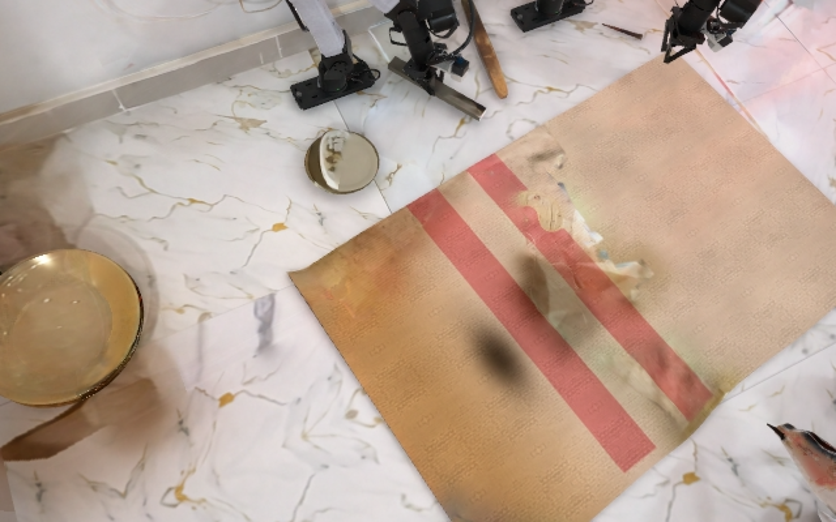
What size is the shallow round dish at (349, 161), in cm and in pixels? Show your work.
Actual span ≈ 13.3 cm
Opposite edges: (317, 160), (377, 160)
Apparent span = 377 − 317 = 60 px
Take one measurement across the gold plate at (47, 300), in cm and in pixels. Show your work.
Actual span ≈ 30.4 cm
Opposite edges: (69, 247), (69, 399)
Apparent span = 399 − 247 = 152 px
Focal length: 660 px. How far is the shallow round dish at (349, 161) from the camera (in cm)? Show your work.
Distance = focal length × actual span ÷ apparent span = 660 × 13.3 ÷ 60 = 146.3 cm
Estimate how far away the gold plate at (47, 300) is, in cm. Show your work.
Distance = focal length × actual span ÷ apparent span = 660 × 30.4 ÷ 152 = 132.0 cm
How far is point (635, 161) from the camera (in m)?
1.564
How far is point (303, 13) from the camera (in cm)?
134.3
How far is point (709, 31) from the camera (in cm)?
144.7
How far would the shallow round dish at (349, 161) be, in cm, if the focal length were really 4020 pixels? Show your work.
Distance = focal length × actual span ÷ apparent span = 4020 × 13.3 ÷ 60 = 891.1 cm
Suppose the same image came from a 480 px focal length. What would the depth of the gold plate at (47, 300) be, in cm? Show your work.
Distance = focal length × actual span ÷ apparent span = 480 × 30.4 ÷ 152 = 96.0 cm
